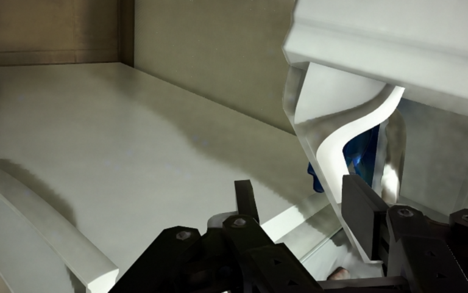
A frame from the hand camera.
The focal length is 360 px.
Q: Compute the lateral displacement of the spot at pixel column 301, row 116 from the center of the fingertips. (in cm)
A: right: 3.4 cm
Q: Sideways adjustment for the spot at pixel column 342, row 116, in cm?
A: right: 6.0 cm
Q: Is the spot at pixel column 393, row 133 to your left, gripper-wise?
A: no
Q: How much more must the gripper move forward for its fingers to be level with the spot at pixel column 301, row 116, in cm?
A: approximately 14.3 cm
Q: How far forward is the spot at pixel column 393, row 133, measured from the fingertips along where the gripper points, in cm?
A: approximately 18.8 cm
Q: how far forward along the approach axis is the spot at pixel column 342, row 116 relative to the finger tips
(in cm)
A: approximately 11.7 cm
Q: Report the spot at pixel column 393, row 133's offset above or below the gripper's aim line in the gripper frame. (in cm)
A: down: 2.7 cm
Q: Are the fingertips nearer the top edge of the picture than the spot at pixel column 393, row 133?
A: no
